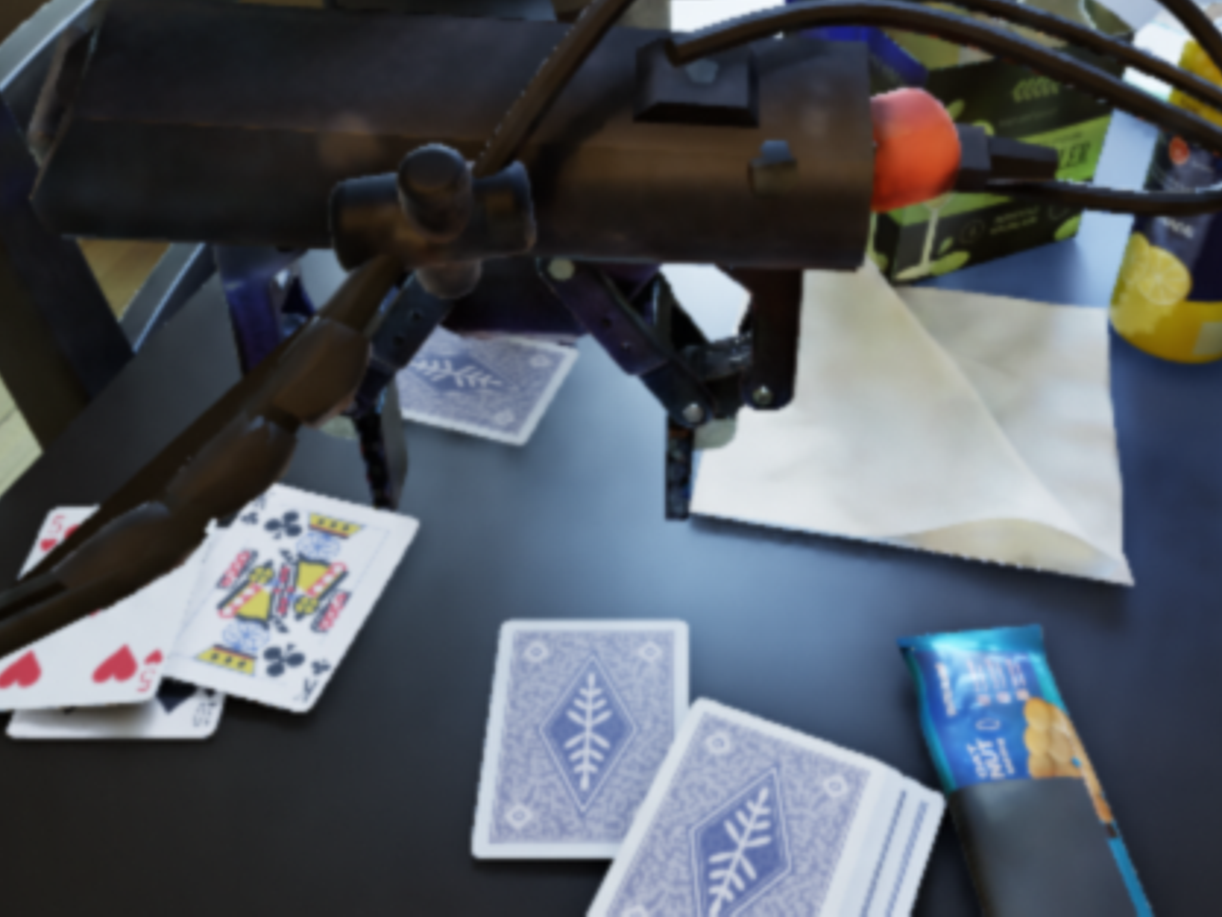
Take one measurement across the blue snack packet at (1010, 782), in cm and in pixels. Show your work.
True span ≈ 4.5 cm
Endpoints: (950, 802), (1086, 757)
Span in pixels = sqrt((1086 - 950)^2 + (802 - 757)^2) = 143 px
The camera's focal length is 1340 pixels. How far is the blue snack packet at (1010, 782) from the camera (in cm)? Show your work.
Distance from the camera = focal length * true span / span in pixels = 1340 * 4.5 / 143 = 42.2 cm
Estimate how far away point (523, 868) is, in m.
0.386
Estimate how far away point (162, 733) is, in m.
0.415
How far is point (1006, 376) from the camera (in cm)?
56.6
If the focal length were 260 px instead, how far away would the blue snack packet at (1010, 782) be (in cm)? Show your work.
Distance from the camera = focal length * true span / span in pixels = 260 * 4.5 / 143 = 8.2 cm
